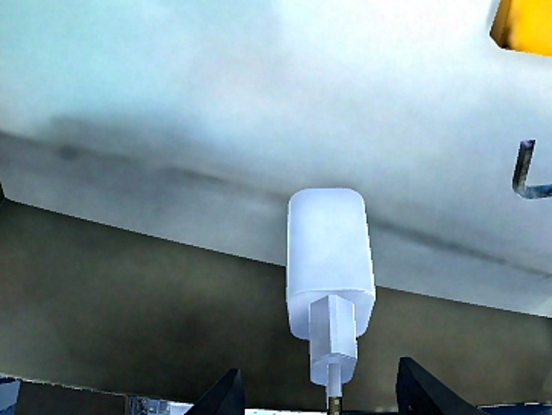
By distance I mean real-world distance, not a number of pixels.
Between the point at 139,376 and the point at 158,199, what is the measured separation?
6.7 cm

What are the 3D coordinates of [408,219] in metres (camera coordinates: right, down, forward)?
(0.052, 0.004, 0.149)

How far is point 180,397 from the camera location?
0.432 feet

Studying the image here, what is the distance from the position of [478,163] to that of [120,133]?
11.8cm

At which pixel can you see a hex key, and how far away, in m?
(525, 190), 0.125 m

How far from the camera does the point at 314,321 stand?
4.42 inches

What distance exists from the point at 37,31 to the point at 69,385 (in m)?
0.12

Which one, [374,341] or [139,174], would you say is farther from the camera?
[374,341]

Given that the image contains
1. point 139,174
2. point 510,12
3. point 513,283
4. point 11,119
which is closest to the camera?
point 510,12

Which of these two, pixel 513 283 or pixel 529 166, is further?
pixel 513 283

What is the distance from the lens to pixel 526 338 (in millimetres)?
206

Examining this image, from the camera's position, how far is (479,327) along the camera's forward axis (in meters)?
0.20

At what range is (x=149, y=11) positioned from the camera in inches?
3.22

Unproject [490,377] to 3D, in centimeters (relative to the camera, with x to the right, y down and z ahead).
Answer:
(11.7, 9.3, 18.0)

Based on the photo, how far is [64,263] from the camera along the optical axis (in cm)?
14.3

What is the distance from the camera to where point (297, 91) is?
10.4 cm

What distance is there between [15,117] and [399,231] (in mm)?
149

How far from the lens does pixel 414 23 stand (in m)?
0.08
